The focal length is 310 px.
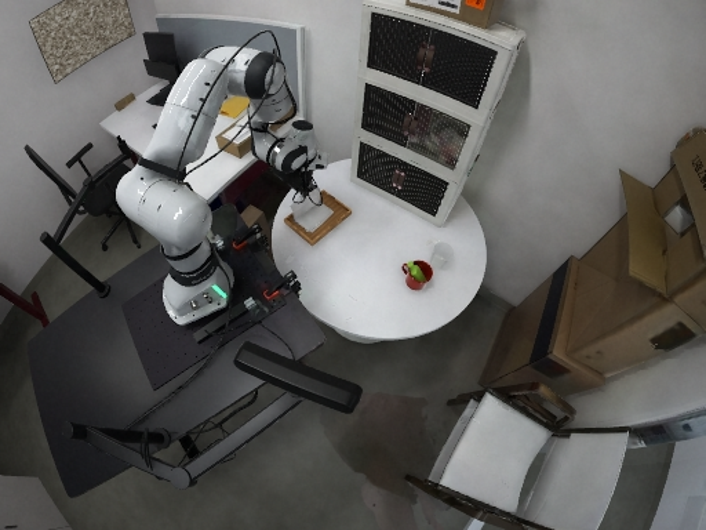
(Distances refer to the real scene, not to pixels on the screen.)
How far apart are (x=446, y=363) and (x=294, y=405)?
1508 millimetres

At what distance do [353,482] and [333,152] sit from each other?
6.222 feet

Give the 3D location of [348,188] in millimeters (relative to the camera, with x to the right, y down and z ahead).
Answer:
(-22, -346, 1377)

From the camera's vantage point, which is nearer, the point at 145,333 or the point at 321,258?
the point at 145,333

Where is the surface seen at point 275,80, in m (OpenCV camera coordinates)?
(-0.152, -0.358, 0.520)

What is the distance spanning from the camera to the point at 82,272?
0.69 metres

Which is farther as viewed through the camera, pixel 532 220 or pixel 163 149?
pixel 532 220

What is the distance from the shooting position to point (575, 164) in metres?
0.98

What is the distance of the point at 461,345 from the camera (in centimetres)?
179.9

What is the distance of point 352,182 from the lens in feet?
4.58

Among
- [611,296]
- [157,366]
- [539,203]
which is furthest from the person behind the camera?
[539,203]

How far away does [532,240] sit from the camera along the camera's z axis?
4.591 feet

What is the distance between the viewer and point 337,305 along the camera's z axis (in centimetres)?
109.5

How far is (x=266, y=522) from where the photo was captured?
1.22 metres

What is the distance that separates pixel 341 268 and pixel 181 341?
2.069 ft

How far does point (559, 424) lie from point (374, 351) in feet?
3.56

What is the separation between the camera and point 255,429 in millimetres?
406
